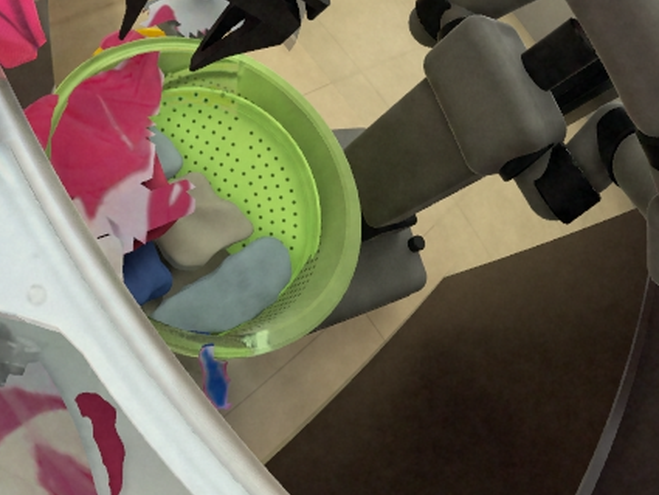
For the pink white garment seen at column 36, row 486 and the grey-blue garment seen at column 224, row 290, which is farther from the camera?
The grey-blue garment
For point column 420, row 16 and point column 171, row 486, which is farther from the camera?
Point column 420, row 16
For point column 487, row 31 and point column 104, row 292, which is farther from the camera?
Point column 487, row 31
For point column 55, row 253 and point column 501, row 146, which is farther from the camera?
Point column 501, row 146
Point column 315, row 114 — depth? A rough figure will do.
57 cm
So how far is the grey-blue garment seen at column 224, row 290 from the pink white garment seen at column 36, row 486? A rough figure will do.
33 cm
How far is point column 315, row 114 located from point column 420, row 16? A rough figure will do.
22 cm
